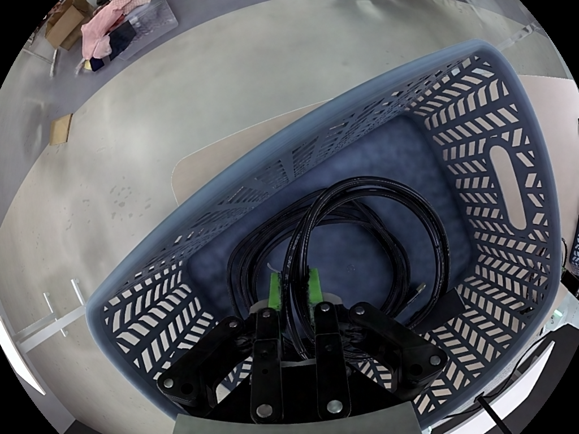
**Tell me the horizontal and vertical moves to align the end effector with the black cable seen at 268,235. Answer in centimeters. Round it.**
2 to the left, then 2 up

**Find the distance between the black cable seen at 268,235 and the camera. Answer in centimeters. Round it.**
18

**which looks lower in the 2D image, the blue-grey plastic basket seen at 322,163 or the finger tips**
the finger tips

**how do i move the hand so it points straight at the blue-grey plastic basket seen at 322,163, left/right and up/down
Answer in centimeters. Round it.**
3 to the right, then 8 up

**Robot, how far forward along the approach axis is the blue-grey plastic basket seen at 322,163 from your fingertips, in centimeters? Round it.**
7

